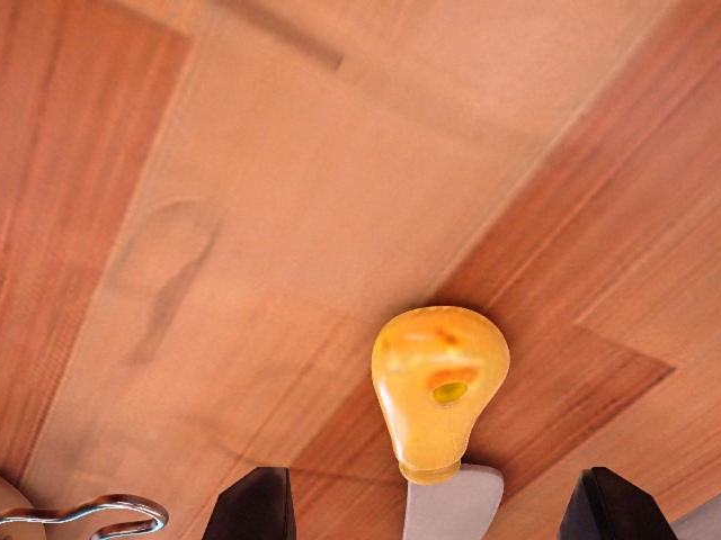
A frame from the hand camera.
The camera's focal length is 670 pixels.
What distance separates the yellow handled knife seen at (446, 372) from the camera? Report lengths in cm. 12.8 centimetres
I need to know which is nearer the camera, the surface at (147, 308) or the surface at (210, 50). the surface at (210, 50)
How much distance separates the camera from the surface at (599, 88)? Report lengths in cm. 10.5 centimetres
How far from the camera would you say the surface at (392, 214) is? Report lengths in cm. 12.1 centimetres
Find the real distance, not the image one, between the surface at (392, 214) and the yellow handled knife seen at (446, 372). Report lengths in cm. 3.2 centimetres
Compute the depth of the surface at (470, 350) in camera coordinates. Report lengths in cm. 12.6 centimetres
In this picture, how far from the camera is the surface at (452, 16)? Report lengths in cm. 9.8 centimetres
